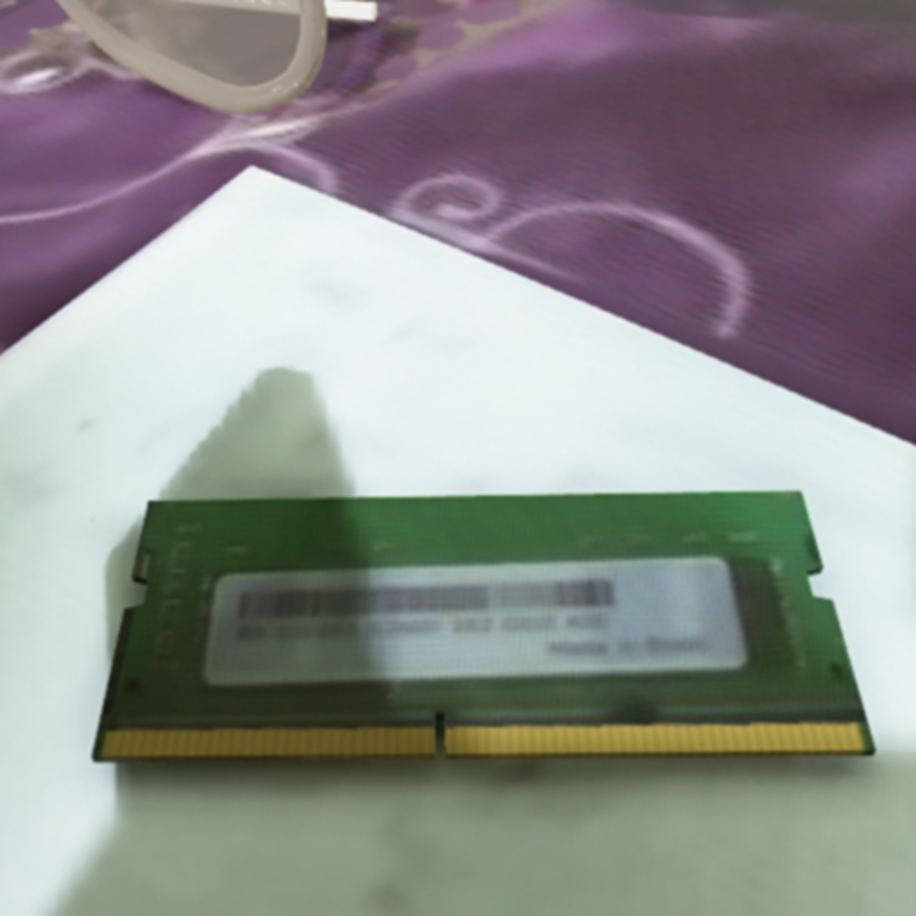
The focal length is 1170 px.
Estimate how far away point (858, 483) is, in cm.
12.7
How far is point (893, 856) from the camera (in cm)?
9.9
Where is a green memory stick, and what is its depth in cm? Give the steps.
Pixel: (319, 638)
Edge pixels: (120, 629), (839, 623)
Apparent span = √((839 - 120)² + (629 - 623)²) = 719 px
True span ≈ 6.9 cm
Distance from the camera = focal length × true span / apparent span = 1170 × 6.9 / 719 = 11.2 cm
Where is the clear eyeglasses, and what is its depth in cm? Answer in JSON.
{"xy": [162, 19], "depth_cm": 19.4}
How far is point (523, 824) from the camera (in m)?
0.102
